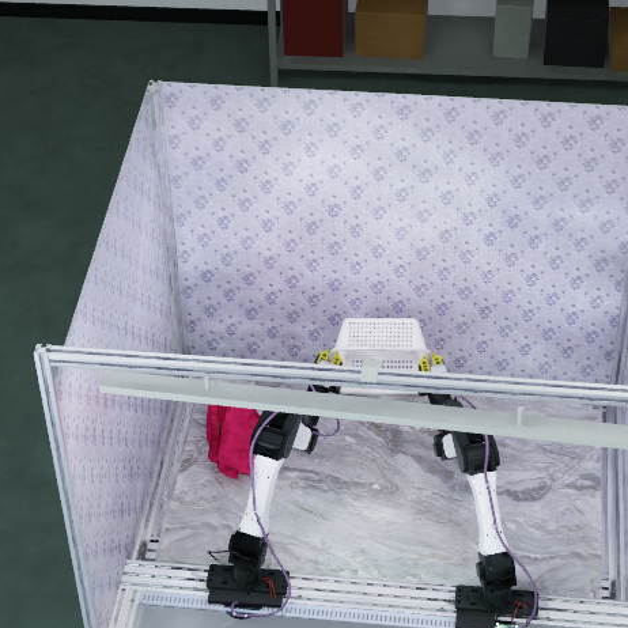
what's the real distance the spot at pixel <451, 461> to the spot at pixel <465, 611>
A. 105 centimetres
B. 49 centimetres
B
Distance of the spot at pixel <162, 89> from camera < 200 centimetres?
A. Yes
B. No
B
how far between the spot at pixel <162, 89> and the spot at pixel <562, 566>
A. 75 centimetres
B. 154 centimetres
B
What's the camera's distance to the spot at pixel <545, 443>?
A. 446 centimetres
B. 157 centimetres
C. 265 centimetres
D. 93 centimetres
A
